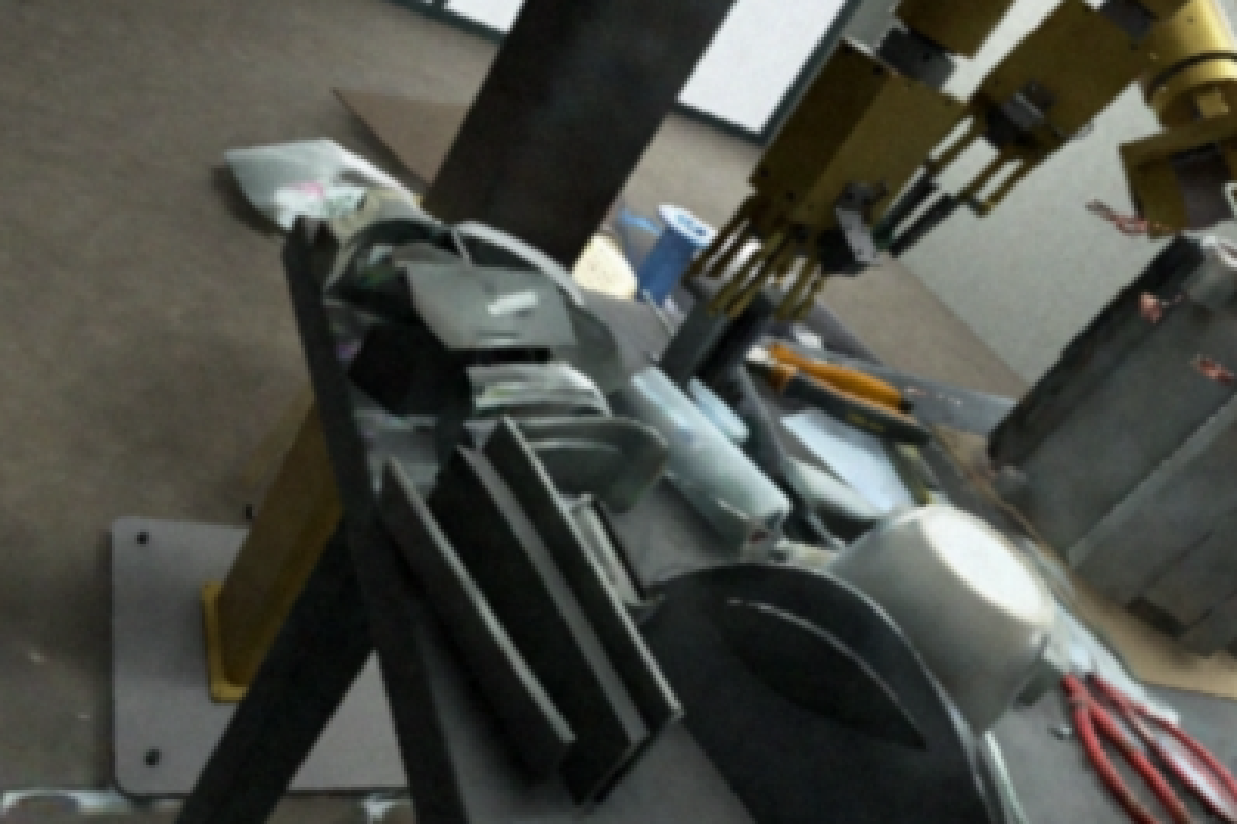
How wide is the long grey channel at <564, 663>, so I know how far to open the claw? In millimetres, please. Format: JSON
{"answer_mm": 67}

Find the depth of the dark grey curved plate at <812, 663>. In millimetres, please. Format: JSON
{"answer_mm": 401}

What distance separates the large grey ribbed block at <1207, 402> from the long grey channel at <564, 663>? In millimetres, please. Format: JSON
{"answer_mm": 548}

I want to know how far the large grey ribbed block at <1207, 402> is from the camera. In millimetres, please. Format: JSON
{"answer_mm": 678}

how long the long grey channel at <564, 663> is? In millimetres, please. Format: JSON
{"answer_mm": 146}

